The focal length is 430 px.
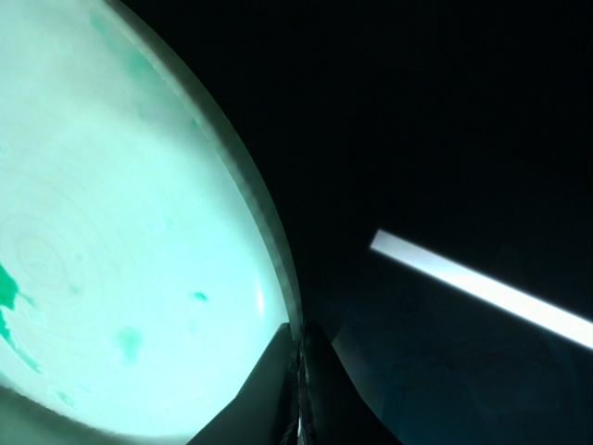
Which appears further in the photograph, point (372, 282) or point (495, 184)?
point (372, 282)

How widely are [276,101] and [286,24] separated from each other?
0.048ft

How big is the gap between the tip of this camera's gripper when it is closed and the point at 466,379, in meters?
0.04

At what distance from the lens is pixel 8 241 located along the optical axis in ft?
0.44

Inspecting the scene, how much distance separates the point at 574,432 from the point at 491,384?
21mm

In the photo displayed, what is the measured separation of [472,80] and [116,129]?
0.254ft

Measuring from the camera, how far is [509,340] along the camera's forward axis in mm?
95

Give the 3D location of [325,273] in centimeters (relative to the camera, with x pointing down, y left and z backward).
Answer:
(1.3, -0.7, -10.5)

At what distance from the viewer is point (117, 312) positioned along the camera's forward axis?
0.13m

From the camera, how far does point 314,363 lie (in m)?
0.07

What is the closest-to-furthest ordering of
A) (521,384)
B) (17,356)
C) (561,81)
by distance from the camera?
(561,81) → (521,384) → (17,356)

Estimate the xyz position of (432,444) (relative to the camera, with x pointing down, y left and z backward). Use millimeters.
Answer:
(62, -38, -120)

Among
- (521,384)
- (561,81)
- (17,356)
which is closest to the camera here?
(561,81)

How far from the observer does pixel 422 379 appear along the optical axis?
0.360 ft

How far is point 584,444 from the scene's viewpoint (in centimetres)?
10.1

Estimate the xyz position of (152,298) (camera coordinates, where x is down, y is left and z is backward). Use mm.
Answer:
(21, 41, -122)

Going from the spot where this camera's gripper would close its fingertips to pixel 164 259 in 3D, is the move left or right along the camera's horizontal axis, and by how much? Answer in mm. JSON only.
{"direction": "left", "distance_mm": 36}

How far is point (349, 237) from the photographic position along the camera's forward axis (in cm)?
9.7

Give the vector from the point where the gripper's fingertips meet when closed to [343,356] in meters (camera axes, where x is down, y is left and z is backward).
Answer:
(0.008, -0.012, -0.018)

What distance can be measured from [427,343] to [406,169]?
0.04 m

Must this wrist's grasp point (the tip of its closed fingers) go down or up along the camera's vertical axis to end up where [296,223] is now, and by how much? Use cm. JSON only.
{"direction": "up", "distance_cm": 2.8}

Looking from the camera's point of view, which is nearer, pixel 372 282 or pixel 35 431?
pixel 372 282

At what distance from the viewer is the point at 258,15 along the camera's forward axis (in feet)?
0.27

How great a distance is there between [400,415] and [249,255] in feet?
0.20

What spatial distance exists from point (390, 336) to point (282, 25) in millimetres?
75

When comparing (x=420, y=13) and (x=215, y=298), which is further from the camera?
(x=215, y=298)

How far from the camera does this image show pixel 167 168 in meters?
0.10
